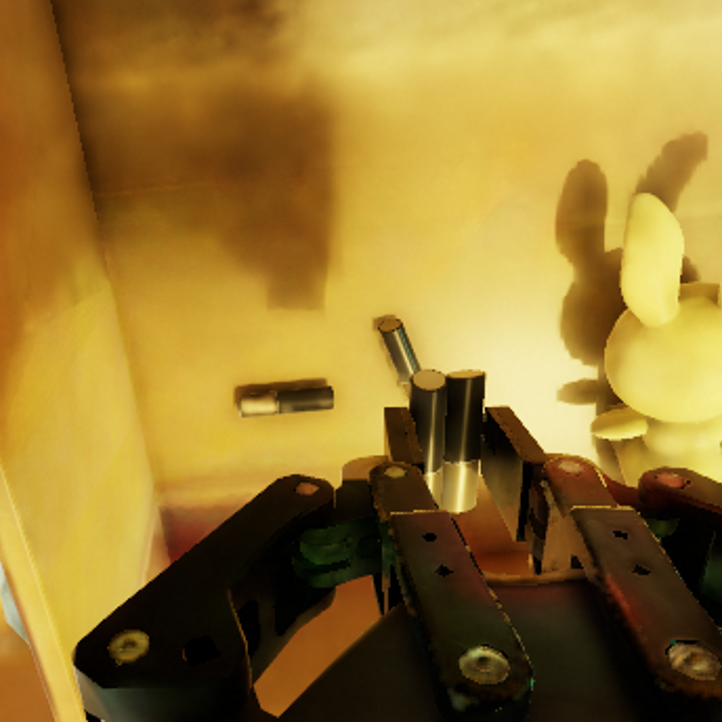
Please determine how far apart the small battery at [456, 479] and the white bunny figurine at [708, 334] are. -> Straight line: 120 mm.
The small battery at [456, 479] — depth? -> Roughly 169 mm from the viewpoint.
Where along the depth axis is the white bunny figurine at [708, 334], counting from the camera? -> It's about 222 mm away.
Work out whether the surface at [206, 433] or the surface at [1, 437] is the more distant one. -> I'd go with the surface at [206, 433].
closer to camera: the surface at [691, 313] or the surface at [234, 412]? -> I'd say the surface at [691, 313].
